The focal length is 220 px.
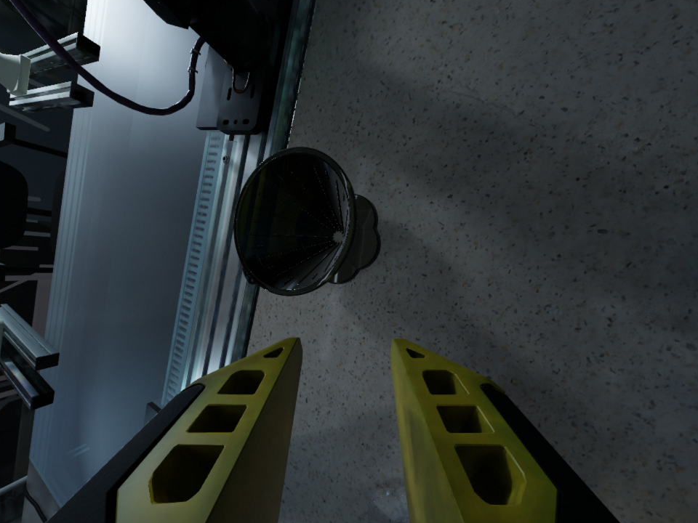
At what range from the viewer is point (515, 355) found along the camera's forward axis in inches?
6.64

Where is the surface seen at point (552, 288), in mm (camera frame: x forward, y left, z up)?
(161, -154, -21)

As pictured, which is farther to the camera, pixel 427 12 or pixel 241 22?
pixel 241 22

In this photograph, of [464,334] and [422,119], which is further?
[422,119]

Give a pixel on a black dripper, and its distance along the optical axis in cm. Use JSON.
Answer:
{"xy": [267, 226], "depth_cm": 19.3}

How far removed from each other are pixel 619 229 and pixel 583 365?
9.9 centimetres

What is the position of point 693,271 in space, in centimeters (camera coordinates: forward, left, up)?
(13.3, -21.8, -0.7)

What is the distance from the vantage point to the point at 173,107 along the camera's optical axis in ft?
0.87

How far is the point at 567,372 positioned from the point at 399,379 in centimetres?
16.7

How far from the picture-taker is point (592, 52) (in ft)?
0.51

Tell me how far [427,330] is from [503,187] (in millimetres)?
136

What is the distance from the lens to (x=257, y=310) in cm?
27.8

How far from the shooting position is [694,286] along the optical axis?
0.435ft

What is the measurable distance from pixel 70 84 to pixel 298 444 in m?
0.75

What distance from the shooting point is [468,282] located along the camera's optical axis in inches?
7.23

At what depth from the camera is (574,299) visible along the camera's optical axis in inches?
6.12

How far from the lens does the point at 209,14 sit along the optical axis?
0.21 meters

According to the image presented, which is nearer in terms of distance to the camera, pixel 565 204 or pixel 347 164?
pixel 565 204
